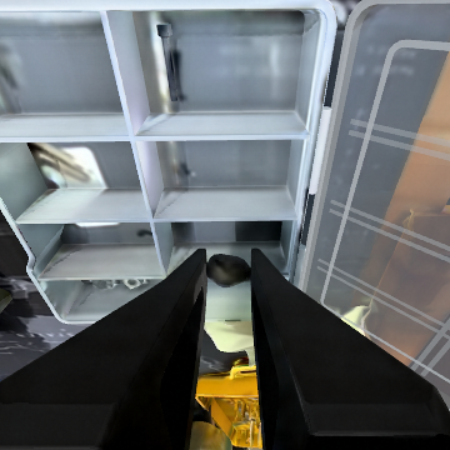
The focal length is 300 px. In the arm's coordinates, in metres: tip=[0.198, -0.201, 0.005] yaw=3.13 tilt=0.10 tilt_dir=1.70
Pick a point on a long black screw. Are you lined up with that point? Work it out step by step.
Long black screw: pixel (163, 34)
Spot straight below the gripper: (229, 218)
Error right in the picture ≈ -0.019 m
Error up in the picture ≈ 0.072 m
Picture right, in the arm's axes = (cos(yaw), sin(yaw)) = (cos(3.13), sin(3.13)) = (-1.000, 0.012)
Picture up, in the arm's axes = (-sin(yaw), cos(yaw)) = (-0.012, -1.000)
Move = error right × picture right + error up × picture up = -0.019 × (-1.000, 0.012) + 0.072 × (-0.012, -1.000) = (0.018, -0.072) m
New position = tip + move = (0.198, -0.201) + (0.018, -0.072) = (0.216, -0.273) m
Length of the move = √(0.018² + (-0.072)²) = 0.074 m
Lined up (within 0.02 m)? 0.074 ≥ 0.02, so no
